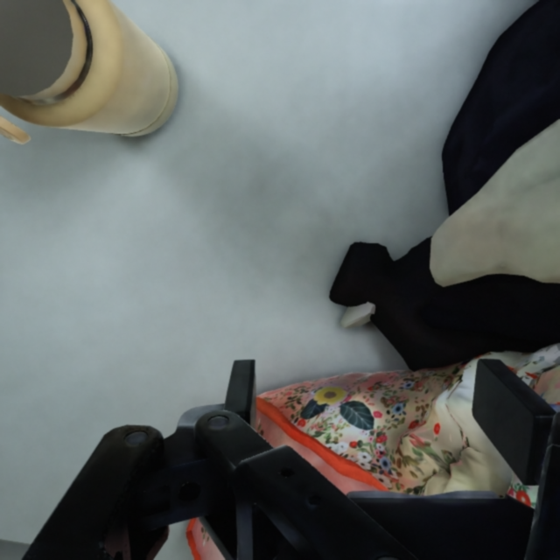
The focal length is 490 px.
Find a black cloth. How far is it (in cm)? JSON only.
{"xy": [434, 319], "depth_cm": 47.6}
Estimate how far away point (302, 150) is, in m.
0.492
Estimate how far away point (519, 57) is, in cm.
43.2
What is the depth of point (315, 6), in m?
0.458
